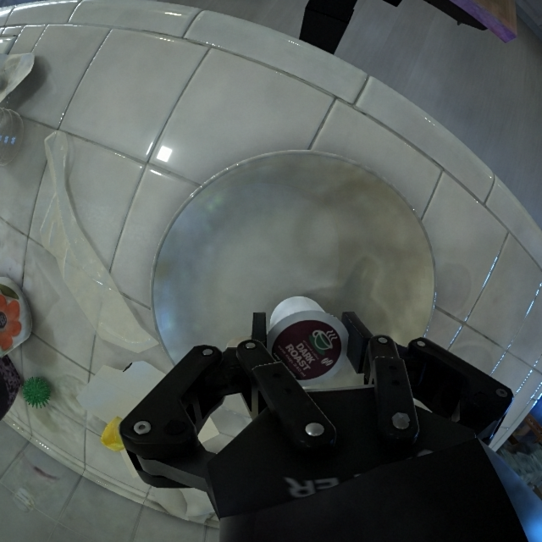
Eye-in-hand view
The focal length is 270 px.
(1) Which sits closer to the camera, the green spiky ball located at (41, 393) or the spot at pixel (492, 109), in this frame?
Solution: The green spiky ball located at (41, 393).
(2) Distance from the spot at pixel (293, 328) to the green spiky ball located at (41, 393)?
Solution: ~0.323 m.
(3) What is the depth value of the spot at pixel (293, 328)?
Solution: ~0.144 m.
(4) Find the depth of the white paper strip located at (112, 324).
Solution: ~0.222 m.
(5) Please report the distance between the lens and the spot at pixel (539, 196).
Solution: ~1.079 m.
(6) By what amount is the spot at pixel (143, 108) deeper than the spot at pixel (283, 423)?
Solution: ~0.111 m.
